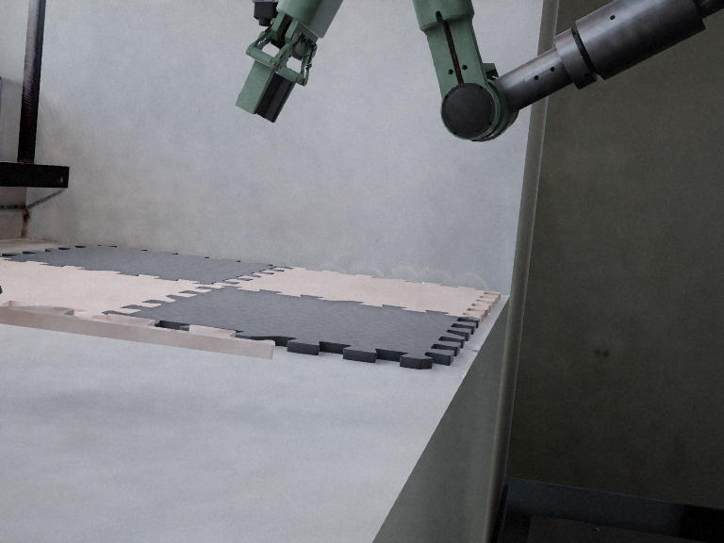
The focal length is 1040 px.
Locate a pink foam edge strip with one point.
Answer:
(220, 337)

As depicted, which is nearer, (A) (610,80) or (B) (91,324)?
(B) (91,324)

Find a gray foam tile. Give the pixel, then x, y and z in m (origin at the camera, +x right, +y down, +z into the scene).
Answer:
(291, 319), at (-0.065, 0.044, 0.962)

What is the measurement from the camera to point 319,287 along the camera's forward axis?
123.2cm

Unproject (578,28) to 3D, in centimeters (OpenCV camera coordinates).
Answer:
(23.6, -26.5, 113.8)

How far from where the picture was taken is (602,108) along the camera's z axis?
208.4cm

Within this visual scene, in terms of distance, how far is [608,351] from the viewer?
2.118 metres

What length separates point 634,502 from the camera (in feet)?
6.957

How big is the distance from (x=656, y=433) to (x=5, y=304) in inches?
60.65

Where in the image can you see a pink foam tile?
(323, 286)

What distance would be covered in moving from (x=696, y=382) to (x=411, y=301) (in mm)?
1108

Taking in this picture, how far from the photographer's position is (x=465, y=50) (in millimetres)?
1143

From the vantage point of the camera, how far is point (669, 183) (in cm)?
206.8

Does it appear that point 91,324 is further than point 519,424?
No

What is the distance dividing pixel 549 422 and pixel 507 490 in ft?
0.560

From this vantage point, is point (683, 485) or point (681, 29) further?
point (683, 485)

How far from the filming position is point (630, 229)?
209.1 centimetres

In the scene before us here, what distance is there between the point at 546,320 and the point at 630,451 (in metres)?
0.313

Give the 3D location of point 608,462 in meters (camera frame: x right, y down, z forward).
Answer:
(0.504, 0.390, 2.135)

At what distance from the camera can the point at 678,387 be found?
2095 mm
